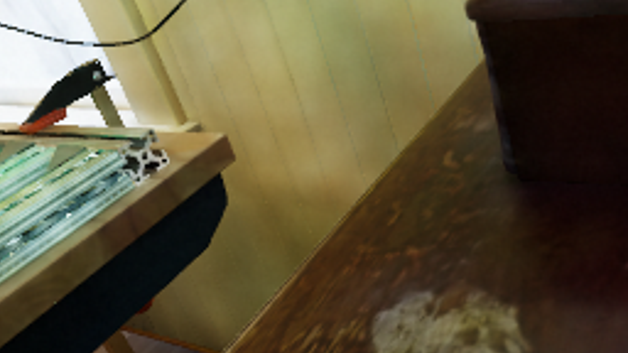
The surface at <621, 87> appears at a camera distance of 0.301 meters.
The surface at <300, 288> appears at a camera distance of 0.369 meters.
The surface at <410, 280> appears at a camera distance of 0.339 meters.
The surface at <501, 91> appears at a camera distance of 0.346 meters.
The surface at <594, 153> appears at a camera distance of 0.334 meters.
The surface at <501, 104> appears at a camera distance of 0.356 meters.
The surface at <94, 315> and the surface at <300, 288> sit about 0.271 meters from each other.
